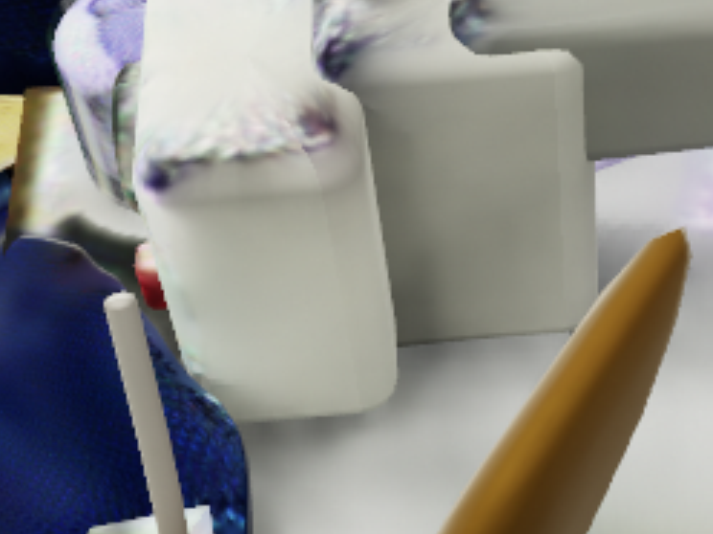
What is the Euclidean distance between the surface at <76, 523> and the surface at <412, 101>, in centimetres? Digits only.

27.2

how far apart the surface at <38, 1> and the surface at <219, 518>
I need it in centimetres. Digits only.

49.7

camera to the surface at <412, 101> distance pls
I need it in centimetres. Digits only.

91.0

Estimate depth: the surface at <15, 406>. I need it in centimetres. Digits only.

101.9

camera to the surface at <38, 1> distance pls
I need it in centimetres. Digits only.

130.3

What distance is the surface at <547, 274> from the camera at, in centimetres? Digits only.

100.1

